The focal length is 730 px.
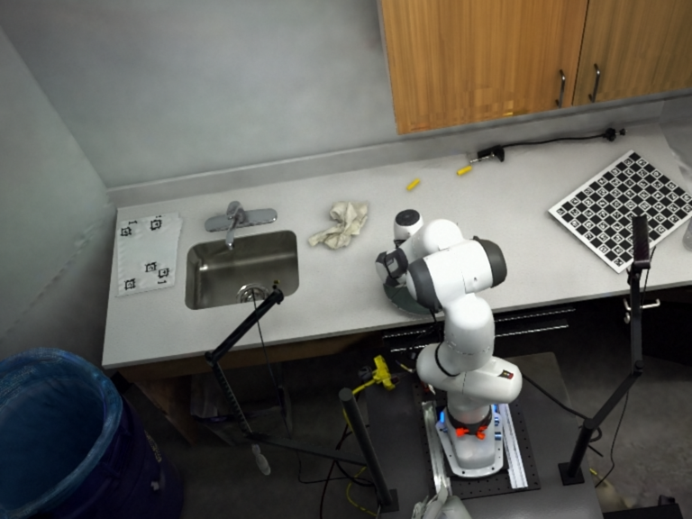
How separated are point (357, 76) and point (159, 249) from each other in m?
0.888

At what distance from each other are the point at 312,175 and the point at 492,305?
0.794 meters

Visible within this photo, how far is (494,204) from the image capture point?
2.387 metres

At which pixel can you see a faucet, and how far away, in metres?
(260, 215), 2.480 metres

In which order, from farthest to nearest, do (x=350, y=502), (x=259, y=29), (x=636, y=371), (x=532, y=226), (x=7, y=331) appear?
(x=350, y=502) > (x=7, y=331) > (x=532, y=226) > (x=259, y=29) > (x=636, y=371)

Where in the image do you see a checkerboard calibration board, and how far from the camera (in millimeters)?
(595, 213), 2287 millimeters

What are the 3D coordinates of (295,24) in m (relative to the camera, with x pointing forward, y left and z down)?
(2.042, 0.140, -0.658)

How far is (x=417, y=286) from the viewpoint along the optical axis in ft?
5.031

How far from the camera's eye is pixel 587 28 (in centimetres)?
170.5

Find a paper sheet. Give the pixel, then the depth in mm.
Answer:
(143, 250), 2486 mm

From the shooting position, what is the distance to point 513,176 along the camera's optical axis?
244.2 cm

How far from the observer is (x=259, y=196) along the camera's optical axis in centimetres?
254.9

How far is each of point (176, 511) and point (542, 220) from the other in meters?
1.746

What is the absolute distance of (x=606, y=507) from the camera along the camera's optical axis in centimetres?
264.0

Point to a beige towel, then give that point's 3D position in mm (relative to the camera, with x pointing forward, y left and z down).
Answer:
(352, 214), at (2375, -22, -145)

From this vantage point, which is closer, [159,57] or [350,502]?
[159,57]

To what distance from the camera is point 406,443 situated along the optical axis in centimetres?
208.7

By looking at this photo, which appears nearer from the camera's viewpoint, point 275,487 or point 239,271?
point 239,271

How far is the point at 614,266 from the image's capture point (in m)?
2.189

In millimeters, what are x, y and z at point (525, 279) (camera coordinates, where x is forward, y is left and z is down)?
(2217, -547, 62)

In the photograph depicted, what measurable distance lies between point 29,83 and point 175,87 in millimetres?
412
